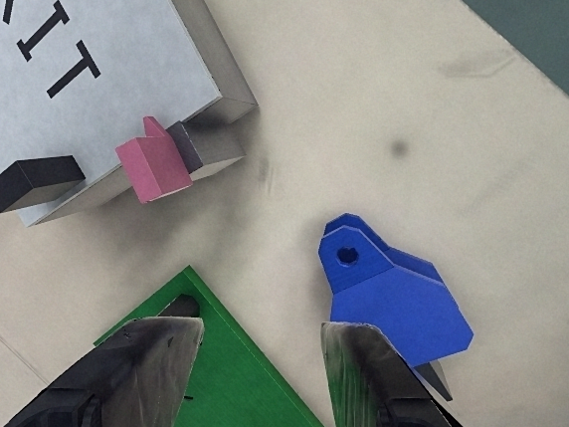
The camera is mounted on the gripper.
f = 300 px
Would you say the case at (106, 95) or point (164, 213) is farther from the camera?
point (164, 213)
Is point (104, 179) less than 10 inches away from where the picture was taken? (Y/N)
Y
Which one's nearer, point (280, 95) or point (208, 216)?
point (280, 95)
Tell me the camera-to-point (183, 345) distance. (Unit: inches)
2.8
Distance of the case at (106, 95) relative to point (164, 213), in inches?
3.3
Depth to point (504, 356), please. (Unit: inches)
6.5
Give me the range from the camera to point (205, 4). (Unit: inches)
5.8
